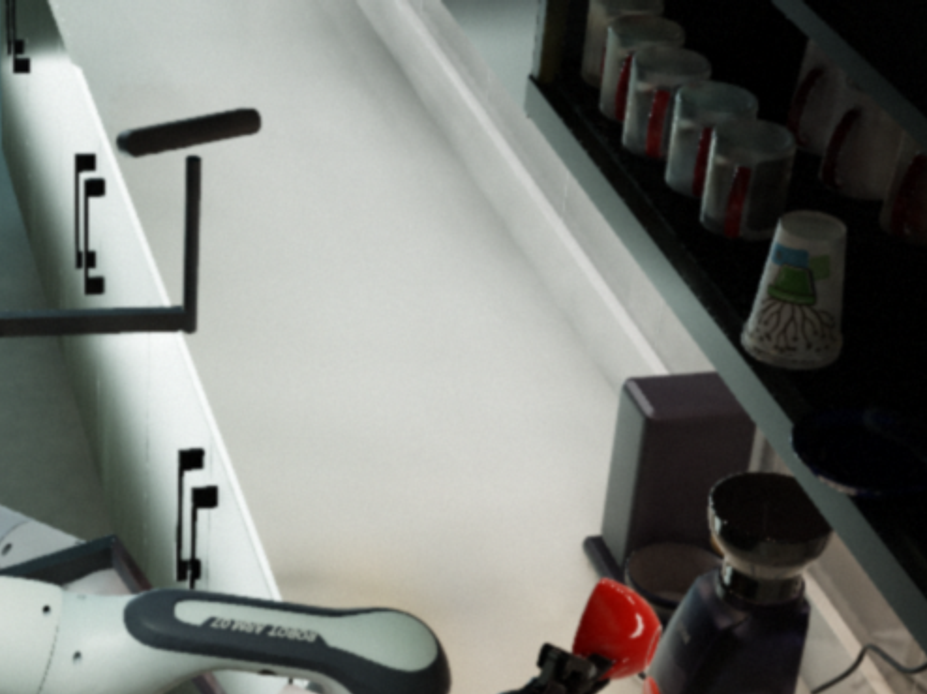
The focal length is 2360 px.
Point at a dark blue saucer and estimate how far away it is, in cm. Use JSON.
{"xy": [920, 456], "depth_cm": 198.5}
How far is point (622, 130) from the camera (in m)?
2.531
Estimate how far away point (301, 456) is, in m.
3.168
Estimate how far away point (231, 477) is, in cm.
314.4
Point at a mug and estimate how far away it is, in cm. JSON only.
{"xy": [747, 150], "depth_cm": 227.6}
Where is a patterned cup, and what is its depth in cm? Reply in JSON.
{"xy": [790, 287], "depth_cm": 208.2}
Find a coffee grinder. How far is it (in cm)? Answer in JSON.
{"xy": [744, 674], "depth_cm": 261.4}
